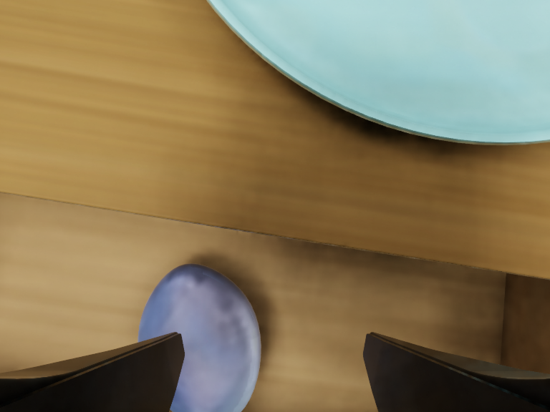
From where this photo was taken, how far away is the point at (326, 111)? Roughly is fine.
In this image, the depth of the point at (326, 111) is roughly 0.14 meters.
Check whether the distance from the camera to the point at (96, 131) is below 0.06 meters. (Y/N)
N.
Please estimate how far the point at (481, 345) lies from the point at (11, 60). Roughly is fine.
From the point at (481, 345) to the point at (11, 60) it is 0.30 meters.
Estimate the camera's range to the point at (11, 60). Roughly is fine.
Looking through the camera, the point at (11, 60) is about 0.14 meters away.
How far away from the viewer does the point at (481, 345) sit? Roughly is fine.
The photo places the point at (481, 345) at a depth of 0.23 meters.
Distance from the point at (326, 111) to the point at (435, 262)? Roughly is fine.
The distance separating the point at (435, 262) and the point at (326, 111) is roughly 0.15 meters.
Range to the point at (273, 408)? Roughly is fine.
The range from the camera to the point at (273, 408) is 0.22 meters.
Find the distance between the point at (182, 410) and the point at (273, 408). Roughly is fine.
Straight-line distance, the point at (182, 410) to the point at (273, 408): 0.07 meters.
